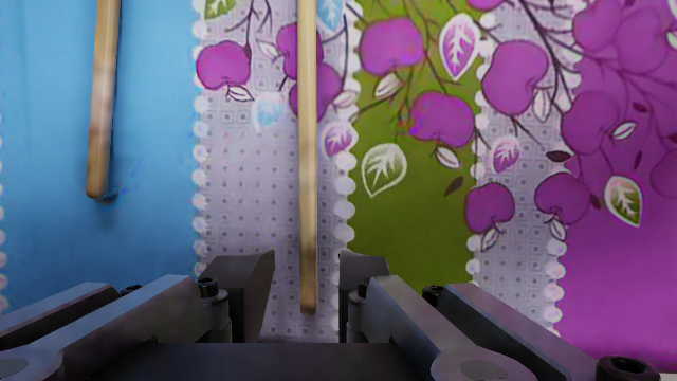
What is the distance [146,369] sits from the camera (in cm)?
6.1

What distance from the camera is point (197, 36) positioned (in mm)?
163

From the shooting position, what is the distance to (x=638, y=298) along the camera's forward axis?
173 mm

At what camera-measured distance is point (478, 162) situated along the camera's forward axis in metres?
0.17

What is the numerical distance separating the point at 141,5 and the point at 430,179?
0.12 metres

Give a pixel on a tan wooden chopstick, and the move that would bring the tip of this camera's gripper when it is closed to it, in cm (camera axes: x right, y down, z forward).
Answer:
(308, 235), offset (0.0, -0.9, 0.2)

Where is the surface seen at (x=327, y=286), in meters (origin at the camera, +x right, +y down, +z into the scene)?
(-0.004, 0.036, 0.173)

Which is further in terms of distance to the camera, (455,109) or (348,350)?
(455,109)

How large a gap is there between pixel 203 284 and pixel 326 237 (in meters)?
0.08

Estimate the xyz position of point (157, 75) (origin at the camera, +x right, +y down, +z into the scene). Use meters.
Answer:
(-0.066, -0.042, 0.165)

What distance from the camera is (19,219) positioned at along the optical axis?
0.563 ft

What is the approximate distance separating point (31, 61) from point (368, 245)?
0.14 meters

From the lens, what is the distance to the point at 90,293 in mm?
74

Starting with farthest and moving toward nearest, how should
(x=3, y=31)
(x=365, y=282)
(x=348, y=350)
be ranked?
(x=3, y=31) → (x=365, y=282) → (x=348, y=350)

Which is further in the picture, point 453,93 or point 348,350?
point 453,93

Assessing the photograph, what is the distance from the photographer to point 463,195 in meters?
0.17

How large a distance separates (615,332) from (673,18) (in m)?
0.12

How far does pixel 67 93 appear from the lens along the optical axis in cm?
16.6
